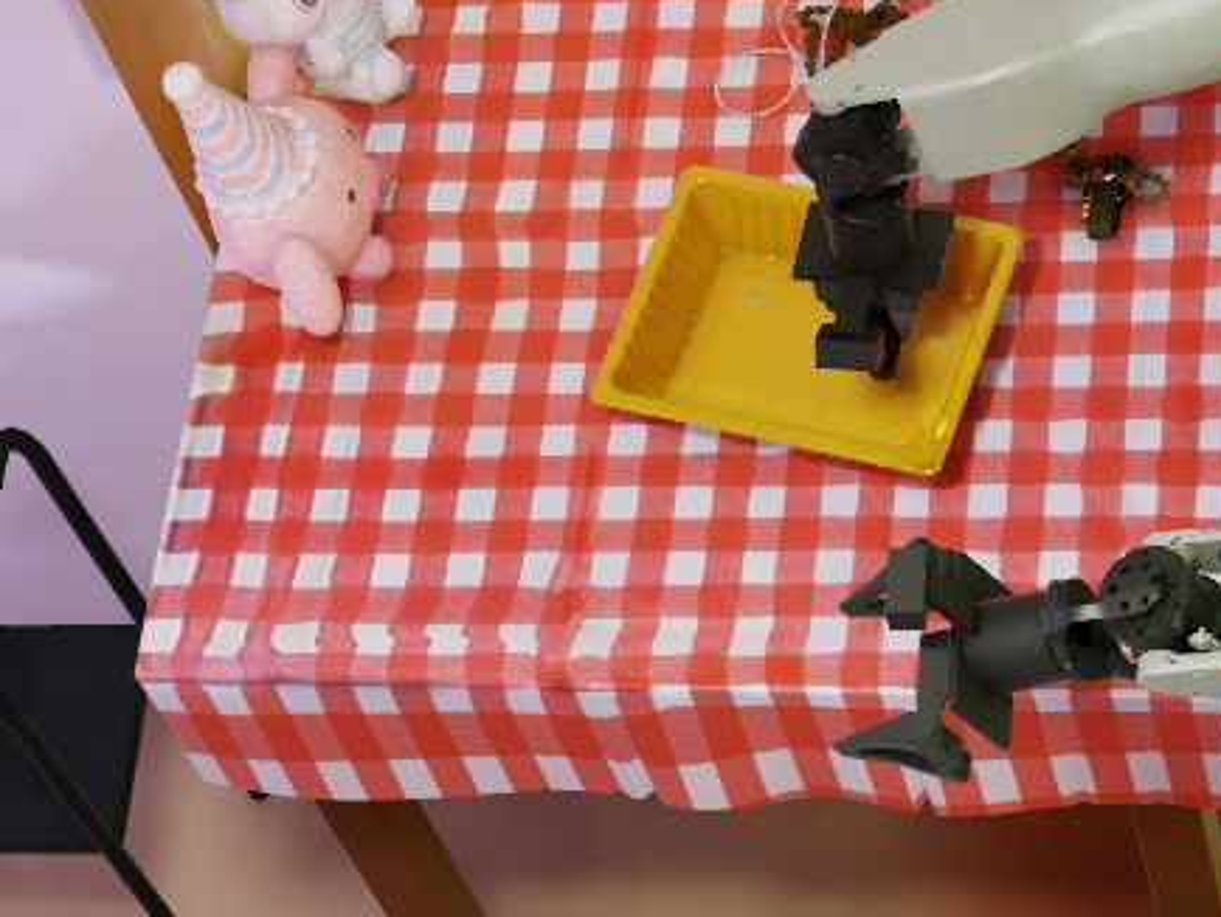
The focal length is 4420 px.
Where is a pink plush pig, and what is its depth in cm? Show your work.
Pixel: (274, 150)
Opposite edges: (213, 228), (348, 121)
Size in pixels = sqrt((348 - 213)^2 + (228 - 121)^2) = 172 px
Physical size ≈ 12.4 cm
Depth = focal length * physical size / size in pixels = 4420 * 12.4 / 172 = 318.7 cm
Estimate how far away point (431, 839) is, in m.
3.494
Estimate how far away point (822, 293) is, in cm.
301.1
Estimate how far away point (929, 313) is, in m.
3.131
